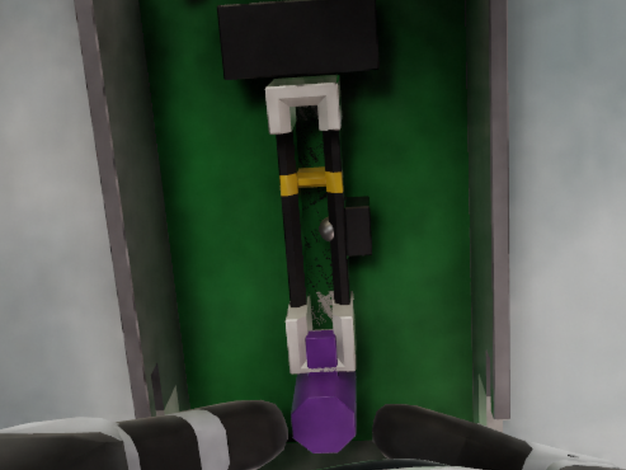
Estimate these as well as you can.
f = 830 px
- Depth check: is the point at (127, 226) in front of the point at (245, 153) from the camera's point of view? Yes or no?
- yes
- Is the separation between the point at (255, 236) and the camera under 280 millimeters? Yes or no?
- yes
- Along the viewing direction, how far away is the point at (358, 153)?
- roughly 166 millimeters
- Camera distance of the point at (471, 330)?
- roughly 175 millimeters
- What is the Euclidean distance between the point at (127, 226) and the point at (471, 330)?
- roughly 76 millimeters
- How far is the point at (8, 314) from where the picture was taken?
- roughly 183 millimeters
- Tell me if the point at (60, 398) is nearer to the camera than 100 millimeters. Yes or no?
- no
